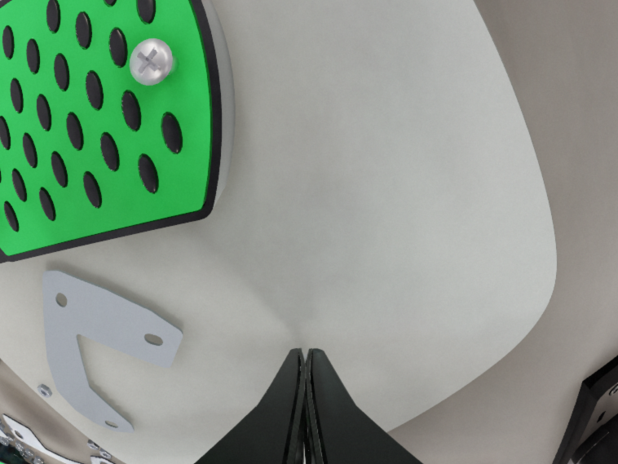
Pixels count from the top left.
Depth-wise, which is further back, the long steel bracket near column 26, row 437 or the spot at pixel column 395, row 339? long steel bracket near column 26, row 437
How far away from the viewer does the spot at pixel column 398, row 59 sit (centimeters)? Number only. 7.7
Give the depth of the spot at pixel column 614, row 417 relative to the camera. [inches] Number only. 6.2
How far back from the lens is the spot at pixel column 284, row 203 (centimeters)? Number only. 9.1
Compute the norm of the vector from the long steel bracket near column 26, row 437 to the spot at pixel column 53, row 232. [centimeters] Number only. 19.6
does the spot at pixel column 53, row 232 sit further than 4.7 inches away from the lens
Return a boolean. False
